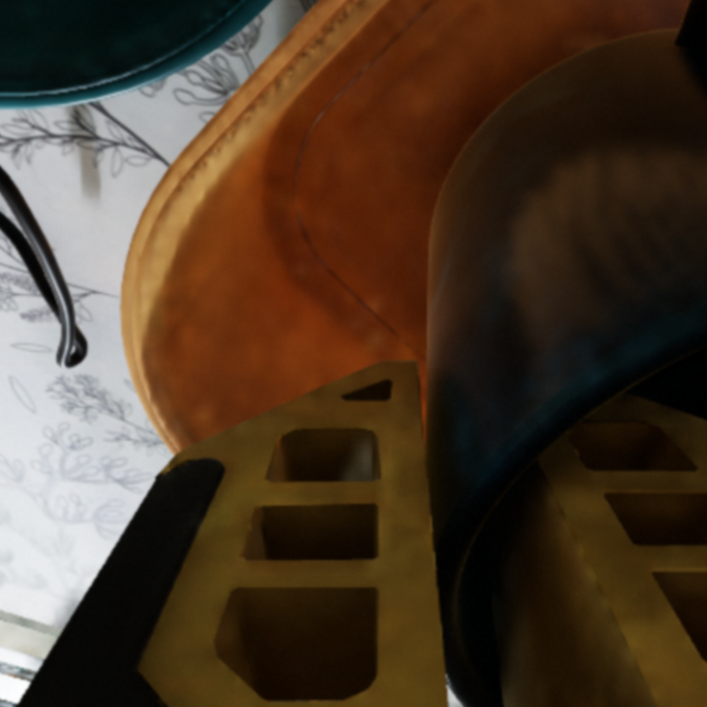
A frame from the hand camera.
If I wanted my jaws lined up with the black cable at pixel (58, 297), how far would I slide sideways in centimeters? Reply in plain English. That's 7.9 cm left.
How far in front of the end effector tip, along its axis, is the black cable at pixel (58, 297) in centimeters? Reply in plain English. 5.1 cm or so.
